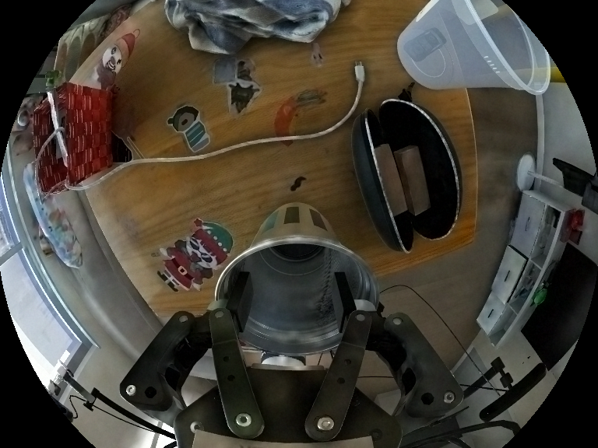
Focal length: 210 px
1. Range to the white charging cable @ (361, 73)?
170 millimeters
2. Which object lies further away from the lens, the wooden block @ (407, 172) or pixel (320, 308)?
the wooden block @ (407, 172)
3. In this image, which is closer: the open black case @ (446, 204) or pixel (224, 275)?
pixel (224, 275)
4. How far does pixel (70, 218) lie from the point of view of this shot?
711 millimeters
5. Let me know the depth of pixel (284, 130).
203 millimeters
